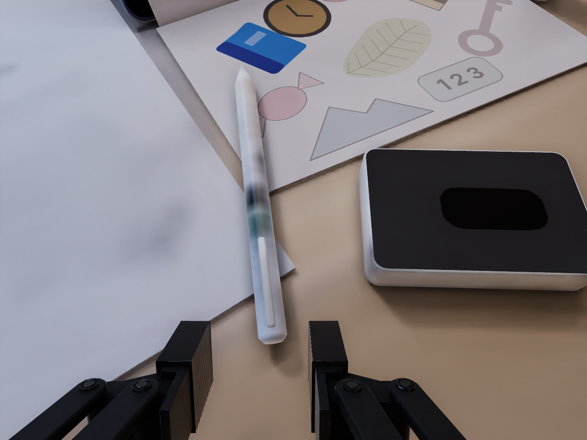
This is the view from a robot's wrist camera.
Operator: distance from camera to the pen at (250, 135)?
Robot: 0.182 meters.
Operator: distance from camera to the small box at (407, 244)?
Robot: 0.149 meters.
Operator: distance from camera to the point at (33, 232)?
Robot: 0.169 meters.
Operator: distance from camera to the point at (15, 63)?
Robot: 0.224 meters.
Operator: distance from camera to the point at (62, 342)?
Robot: 0.146 meters.
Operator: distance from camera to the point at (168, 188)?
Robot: 0.181 meters.
